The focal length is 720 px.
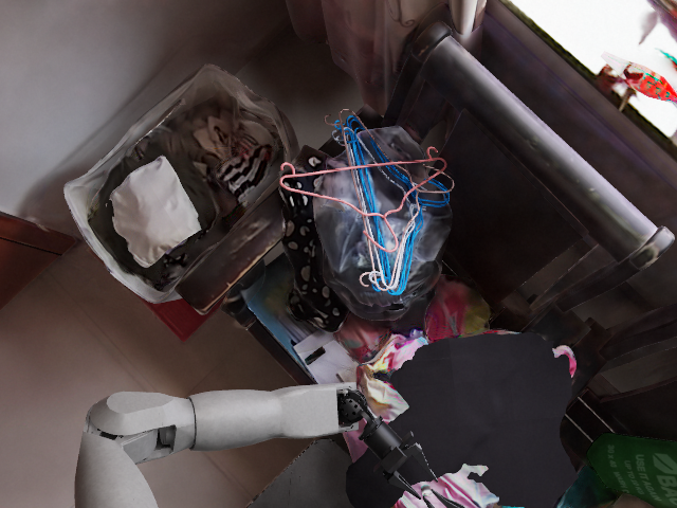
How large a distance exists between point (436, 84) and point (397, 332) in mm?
601

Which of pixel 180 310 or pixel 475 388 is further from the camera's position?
pixel 180 310

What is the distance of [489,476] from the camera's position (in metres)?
1.468

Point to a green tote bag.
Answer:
[655, 463]

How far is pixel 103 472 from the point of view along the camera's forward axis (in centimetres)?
106.7

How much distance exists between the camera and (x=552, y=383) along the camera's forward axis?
1.489 metres

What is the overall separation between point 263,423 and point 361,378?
0.431 meters

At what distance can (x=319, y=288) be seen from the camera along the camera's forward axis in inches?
67.23

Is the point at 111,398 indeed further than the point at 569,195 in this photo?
No

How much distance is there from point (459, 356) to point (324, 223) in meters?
0.400

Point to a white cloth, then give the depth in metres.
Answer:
[150, 235], 1.741 metres

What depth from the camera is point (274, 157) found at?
1.796 metres

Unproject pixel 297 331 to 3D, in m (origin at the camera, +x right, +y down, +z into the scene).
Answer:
(-0.104, 0.198, 1.830)

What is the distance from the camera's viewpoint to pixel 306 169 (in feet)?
5.274

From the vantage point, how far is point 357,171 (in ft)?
5.031

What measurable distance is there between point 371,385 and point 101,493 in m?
0.718

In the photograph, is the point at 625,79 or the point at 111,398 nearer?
the point at 111,398

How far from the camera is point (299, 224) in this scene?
5.322 ft

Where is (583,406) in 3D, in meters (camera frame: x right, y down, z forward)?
(0.618, 0.386, 1.796)
